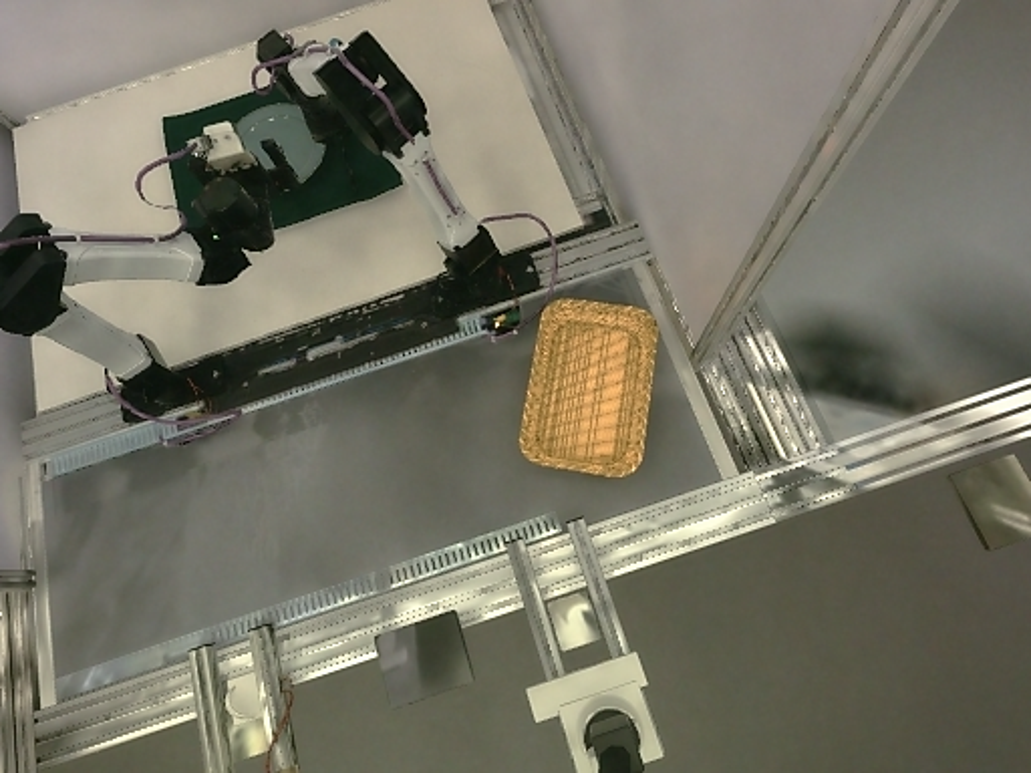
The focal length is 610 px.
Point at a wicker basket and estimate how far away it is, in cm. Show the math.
Location: (595, 421)
Opposite edges: (577, 470), (604, 304)
Size in pixels = √((604 - 577)² + (470 - 304)²) = 168 px
True size ≈ 29.5 cm
Distance from the camera = focal length · true size / size in pixels = 610 · 29.5 / 168 = 107.1 cm
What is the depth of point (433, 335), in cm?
113.5
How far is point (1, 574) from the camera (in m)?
1.005
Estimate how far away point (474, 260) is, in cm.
102.0
